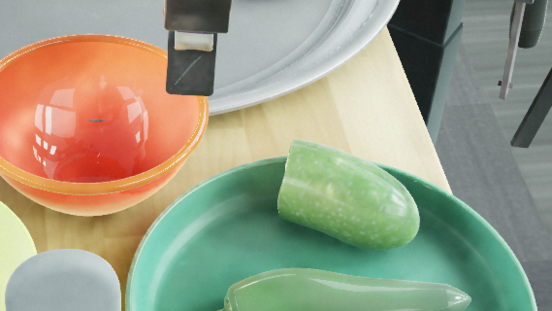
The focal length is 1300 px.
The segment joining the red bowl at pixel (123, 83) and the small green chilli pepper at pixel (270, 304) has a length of 16 cm.
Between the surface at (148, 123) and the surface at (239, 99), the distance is 5 cm.
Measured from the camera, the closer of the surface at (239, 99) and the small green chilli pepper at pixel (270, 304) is the small green chilli pepper at pixel (270, 304).
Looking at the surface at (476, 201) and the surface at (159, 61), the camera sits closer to the surface at (159, 61).
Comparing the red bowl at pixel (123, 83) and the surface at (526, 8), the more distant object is the surface at (526, 8).
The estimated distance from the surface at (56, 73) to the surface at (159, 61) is 5 cm.
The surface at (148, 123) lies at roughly 66 cm from the camera.
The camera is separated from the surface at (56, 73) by 66 cm.
